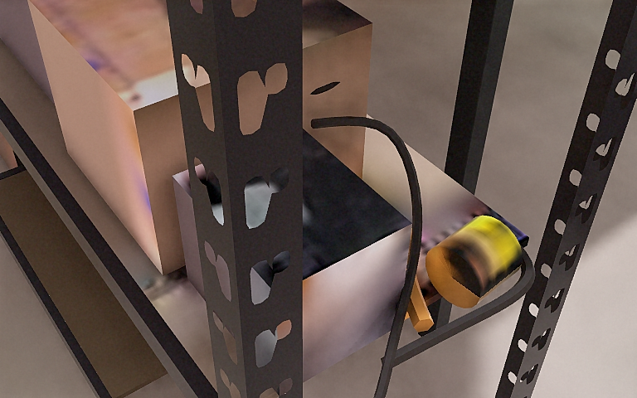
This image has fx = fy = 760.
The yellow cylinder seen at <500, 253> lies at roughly 20.8 in from the camera.
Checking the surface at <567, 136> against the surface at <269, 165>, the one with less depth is the surface at <269, 165>.
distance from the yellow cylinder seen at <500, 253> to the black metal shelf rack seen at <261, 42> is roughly 12.2 in
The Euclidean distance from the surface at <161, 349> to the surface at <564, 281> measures 12.2 in.
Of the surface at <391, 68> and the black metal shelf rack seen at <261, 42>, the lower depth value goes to the black metal shelf rack seen at <261, 42>.
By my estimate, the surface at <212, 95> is 11.0 in from the camera.
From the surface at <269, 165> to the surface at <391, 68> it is 54.2 in.
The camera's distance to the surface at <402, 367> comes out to 42.0 in.
